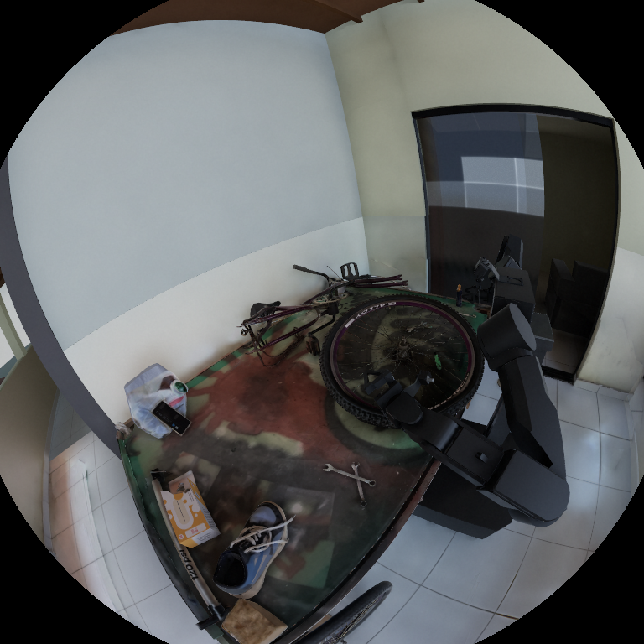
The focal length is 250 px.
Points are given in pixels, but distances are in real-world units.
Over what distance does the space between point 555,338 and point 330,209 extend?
2.759 metres

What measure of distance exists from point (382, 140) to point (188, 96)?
1541 millimetres

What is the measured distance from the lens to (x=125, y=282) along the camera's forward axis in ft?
3.110

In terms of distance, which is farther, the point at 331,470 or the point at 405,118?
the point at 405,118

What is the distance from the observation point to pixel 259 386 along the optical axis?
1018 mm

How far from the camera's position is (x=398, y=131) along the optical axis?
1512mm

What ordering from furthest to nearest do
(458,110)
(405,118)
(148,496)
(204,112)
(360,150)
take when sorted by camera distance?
(360,150), (405,118), (458,110), (204,112), (148,496)

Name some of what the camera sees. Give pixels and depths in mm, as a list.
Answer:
- black tire (474, 352): 809 mm
- sneaker (246, 563): 332 mm
- yellow-white cardboard box (182, 504): 494 mm
- plastic bag (156, 384): 832 mm

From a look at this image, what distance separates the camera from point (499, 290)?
0.512m

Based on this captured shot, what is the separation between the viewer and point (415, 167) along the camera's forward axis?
160.9 cm

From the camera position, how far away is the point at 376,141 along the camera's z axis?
1.687 metres

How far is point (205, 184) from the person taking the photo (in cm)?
112.4

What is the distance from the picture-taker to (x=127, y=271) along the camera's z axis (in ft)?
3.092

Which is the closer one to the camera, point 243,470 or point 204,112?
point 243,470

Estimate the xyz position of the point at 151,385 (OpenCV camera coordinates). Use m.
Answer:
(-0.705, 0.261, 0.823)

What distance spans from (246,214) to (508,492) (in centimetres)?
165.1

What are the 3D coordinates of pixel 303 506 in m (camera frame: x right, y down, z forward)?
(-0.052, 0.504, 0.541)

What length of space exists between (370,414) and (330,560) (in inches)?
17.88
